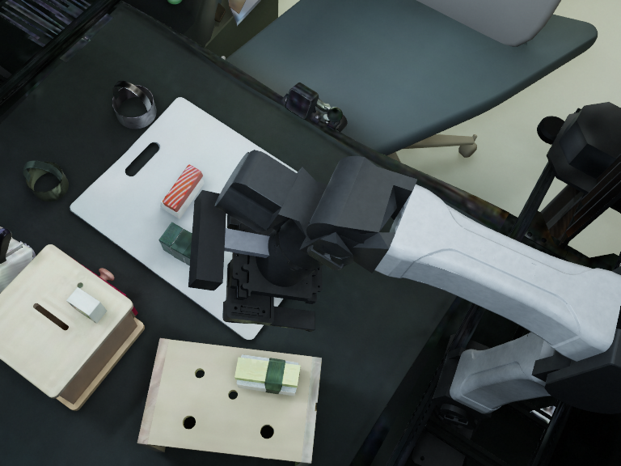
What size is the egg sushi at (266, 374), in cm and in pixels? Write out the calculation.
Actual span ≈ 7.5 cm
Opposite edges: (236, 369), (298, 380)
Span in pixels = √((298 - 236)² + (380 - 369)²) = 63 px
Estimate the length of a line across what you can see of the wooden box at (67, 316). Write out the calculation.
Actual span ≈ 17.6 cm
Opposite edges: (21, 374), (106, 269)
Span in pixels = √((106 - 21)² + (374 - 269)²) = 135 px
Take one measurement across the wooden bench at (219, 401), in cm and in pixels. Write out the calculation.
Actual span ≈ 20.6 cm
Opposite edges: (148, 393), (316, 414)
Span in pixels = √((316 - 148)² + (414 - 393)²) = 169 px
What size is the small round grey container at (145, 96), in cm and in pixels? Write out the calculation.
Actual span ≈ 7.4 cm
Opposite edges: (112, 104), (155, 104)
Span in pixels = 155 - 112 = 43 px
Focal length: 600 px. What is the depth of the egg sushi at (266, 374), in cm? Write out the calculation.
Distance from the camera = focal length · actual span / span in pixels = 600 · 7.5 / 63 = 71.4 cm
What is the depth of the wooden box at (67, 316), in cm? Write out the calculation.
Distance from the camera = focal length · actual span / span in pixels = 600 · 17.6 / 135 = 78.2 cm
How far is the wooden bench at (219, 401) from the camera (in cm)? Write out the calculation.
Distance from the camera = focal length · actual span / span in pixels = 600 · 20.6 / 169 = 73.1 cm
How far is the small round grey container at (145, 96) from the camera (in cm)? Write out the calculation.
Distance from the camera = focal length · actual span / span in pixels = 600 · 7.4 / 43 = 103.3 cm
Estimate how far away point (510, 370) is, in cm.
60.4
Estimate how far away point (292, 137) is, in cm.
103.7
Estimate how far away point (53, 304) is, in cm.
77.6
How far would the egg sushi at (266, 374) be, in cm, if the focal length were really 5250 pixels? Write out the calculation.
Distance from the camera = focal length · actual span / span in pixels = 5250 · 7.5 / 63 = 625.0 cm
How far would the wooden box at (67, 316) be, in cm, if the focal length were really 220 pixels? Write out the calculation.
Distance from the camera = focal length · actual span / span in pixels = 220 · 17.6 / 135 = 28.7 cm
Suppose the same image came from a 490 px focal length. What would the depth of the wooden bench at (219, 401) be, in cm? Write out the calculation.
Distance from the camera = focal length · actual span / span in pixels = 490 · 20.6 / 169 = 59.7 cm
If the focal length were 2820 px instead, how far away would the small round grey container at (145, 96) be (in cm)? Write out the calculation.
Distance from the camera = focal length · actual span / span in pixels = 2820 · 7.4 / 43 = 485.3 cm
